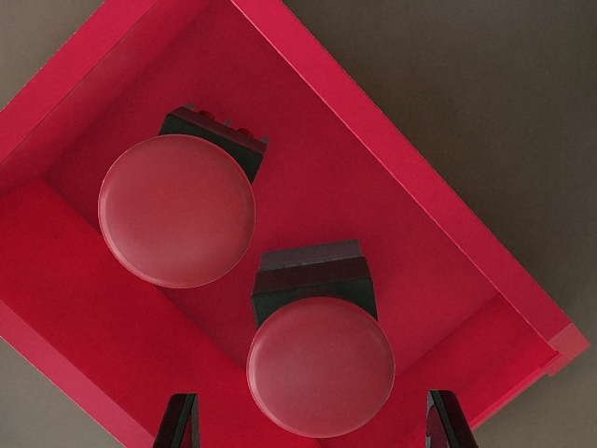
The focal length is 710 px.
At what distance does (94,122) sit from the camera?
244mm

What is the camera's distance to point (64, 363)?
0.620ft

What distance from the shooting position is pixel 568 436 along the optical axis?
278 mm

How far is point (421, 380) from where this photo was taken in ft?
0.857

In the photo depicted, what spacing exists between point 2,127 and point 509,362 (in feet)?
0.568

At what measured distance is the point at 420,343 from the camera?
0.264 meters

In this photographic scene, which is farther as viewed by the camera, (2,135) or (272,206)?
(272,206)

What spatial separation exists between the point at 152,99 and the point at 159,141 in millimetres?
72

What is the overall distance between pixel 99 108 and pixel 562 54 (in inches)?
6.08

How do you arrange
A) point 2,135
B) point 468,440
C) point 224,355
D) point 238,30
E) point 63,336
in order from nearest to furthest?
point 468,440 → point 2,135 → point 63,336 → point 238,30 → point 224,355

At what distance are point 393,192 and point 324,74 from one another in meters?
0.088

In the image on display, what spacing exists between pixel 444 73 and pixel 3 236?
0.150 metres

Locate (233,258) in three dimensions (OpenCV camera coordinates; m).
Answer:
(-0.017, 0.009, 0.182)

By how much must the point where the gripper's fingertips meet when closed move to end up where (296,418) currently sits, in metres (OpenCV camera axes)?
(-0.004, 0.004, 0.014)

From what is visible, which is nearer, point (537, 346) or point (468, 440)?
point (468, 440)

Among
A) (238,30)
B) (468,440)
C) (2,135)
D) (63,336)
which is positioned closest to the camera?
(468,440)

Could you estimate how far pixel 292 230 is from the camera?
0.831 feet

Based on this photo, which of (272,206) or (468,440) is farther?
(272,206)

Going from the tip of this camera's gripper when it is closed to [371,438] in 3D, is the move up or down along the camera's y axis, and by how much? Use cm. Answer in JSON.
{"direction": "down", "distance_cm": 3.0}

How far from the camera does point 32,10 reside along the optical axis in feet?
0.781

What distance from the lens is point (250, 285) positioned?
0.259 m

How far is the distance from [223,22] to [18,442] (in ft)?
0.596

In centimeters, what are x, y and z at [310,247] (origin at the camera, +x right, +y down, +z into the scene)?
(0.4, 0.8, 25.1)

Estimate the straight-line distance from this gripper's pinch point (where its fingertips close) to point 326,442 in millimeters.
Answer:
100

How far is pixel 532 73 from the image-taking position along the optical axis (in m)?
0.243

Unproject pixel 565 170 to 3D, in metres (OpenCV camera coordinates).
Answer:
(0.094, -0.019, 0.251)

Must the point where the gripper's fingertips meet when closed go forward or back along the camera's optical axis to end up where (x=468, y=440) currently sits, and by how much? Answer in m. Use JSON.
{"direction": "back", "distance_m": 0.030}
